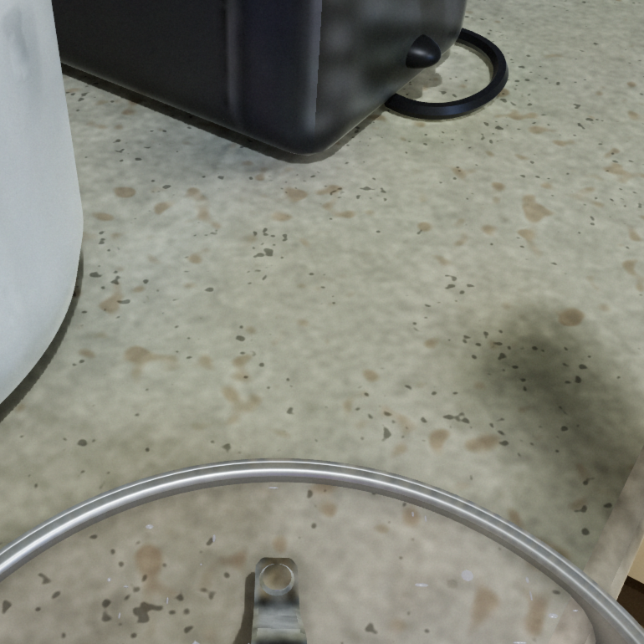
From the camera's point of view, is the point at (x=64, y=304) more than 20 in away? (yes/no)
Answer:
No.
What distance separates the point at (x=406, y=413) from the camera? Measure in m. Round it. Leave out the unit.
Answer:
0.29
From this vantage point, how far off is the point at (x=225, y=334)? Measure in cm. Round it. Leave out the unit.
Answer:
31
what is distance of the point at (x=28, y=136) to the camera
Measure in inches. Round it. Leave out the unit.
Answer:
9
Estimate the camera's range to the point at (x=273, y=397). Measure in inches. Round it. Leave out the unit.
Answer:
11
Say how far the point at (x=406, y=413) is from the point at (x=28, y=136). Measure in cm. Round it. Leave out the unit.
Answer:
15
